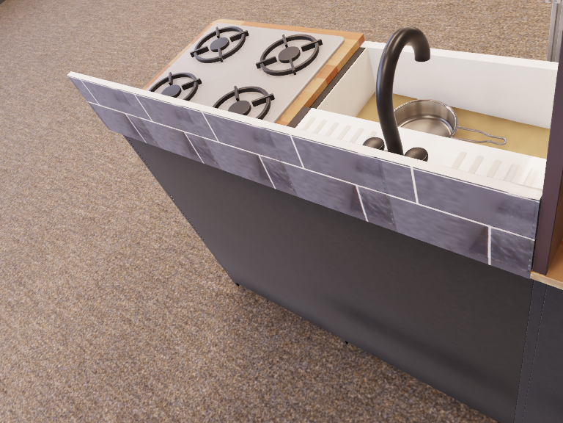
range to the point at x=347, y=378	95 centimeters.
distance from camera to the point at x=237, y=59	77 centimeters.
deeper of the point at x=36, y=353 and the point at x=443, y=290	The point at x=36, y=353.
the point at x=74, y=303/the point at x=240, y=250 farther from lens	The point at x=74, y=303.
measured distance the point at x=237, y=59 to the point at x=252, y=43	4 centimeters.
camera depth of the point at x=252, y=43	79 centimeters.
